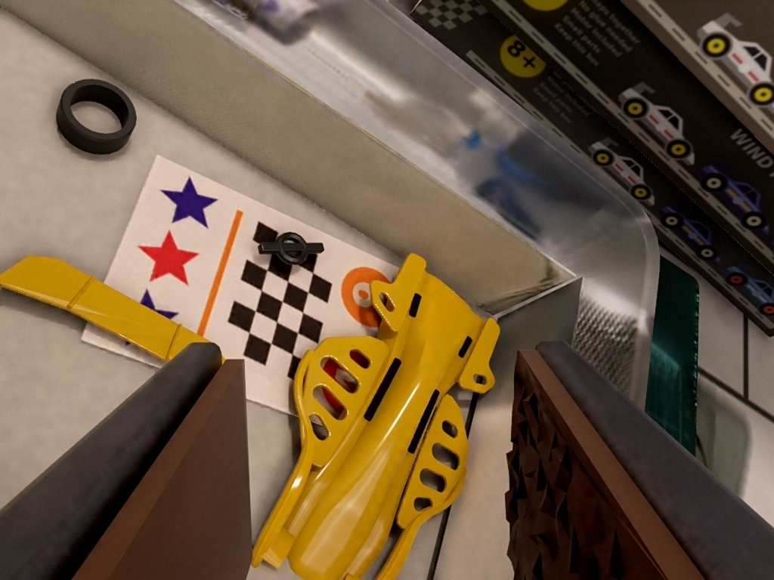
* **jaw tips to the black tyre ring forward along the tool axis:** 13.4 cm
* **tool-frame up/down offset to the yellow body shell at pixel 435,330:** Down 2.5 cm
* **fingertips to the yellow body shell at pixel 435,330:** 15.5 cm
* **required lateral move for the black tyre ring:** Left
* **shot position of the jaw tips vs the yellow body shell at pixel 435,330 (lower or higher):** Lower
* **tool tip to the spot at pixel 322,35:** 21.4 cm
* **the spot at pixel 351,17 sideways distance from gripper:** Left 1.0 cm
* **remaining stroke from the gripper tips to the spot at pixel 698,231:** 26.9 cm
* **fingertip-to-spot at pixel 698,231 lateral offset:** Right 15.1 cm
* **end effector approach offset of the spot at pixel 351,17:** 19.8 cm
